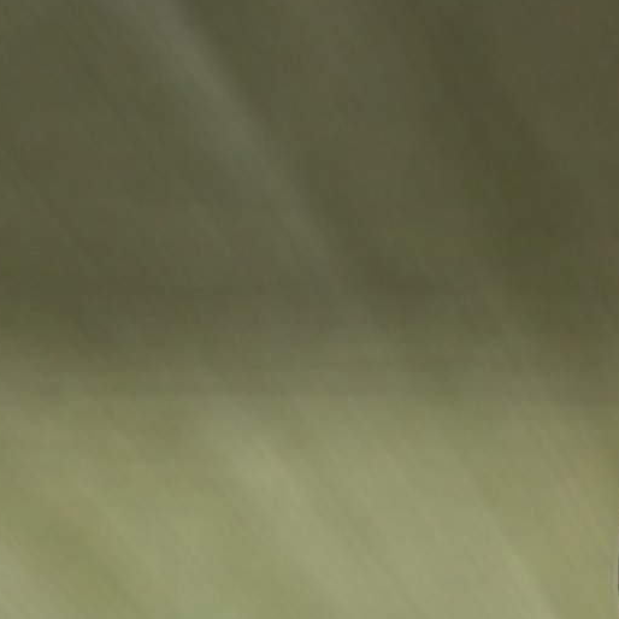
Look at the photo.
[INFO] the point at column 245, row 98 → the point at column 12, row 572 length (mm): 73
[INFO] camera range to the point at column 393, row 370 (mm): 160
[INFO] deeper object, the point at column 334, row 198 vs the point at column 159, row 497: point at column 159, row 497
